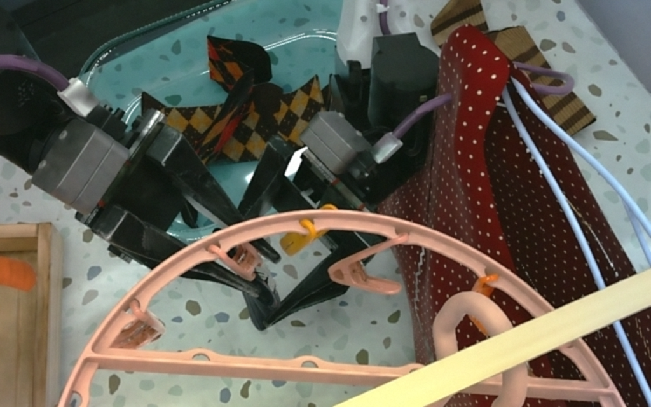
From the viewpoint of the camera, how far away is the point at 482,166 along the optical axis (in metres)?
0.548

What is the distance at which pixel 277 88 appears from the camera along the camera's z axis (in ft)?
3.086

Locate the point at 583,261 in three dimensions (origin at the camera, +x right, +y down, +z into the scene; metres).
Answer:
(0.193, 0.043, 0.617)

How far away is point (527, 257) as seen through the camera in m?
0.703

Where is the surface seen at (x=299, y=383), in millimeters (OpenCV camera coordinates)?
(-28, 188, 865)

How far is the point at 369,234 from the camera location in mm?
627

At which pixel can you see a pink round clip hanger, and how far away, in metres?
(103, 352), 0.446 metres

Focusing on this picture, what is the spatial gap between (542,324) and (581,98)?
77.9 cm

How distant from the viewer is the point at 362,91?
2.346ft

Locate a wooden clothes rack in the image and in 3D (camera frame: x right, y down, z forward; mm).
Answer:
[529,344], at (70, 48, 285)

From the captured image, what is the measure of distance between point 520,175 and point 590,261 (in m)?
0.111

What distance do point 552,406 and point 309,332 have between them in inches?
14.48

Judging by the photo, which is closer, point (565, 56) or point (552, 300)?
point (552, 300)

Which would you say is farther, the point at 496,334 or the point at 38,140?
the point at 38,140

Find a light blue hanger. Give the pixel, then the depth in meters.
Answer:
(643,221), 0.455 meters

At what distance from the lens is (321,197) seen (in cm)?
68.7

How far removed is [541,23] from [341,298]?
44.1cm

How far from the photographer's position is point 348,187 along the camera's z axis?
0.643 meters

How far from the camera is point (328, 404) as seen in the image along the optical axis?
2.822ft

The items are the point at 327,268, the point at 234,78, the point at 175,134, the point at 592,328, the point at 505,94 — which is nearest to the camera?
the point at 592,328
